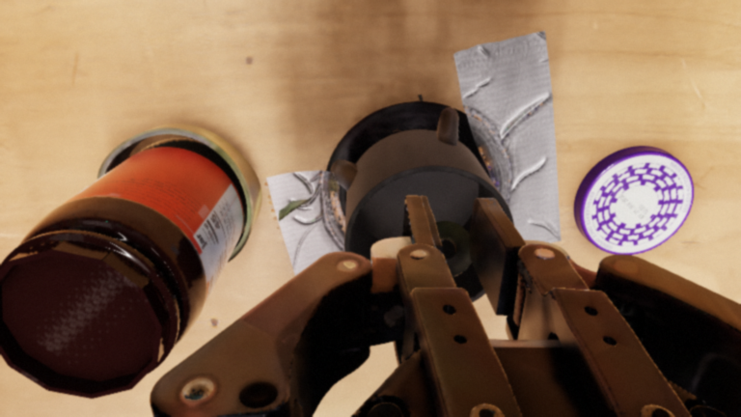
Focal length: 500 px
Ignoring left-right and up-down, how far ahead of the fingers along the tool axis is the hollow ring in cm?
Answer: 9.7 cm.
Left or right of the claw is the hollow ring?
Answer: Left.
